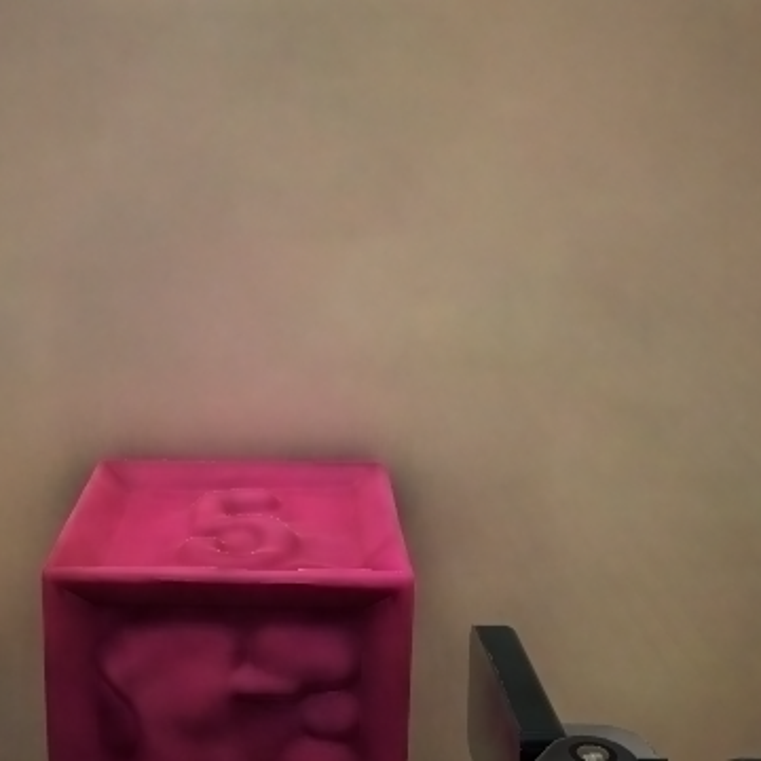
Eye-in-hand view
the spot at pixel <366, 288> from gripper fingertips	7 cm
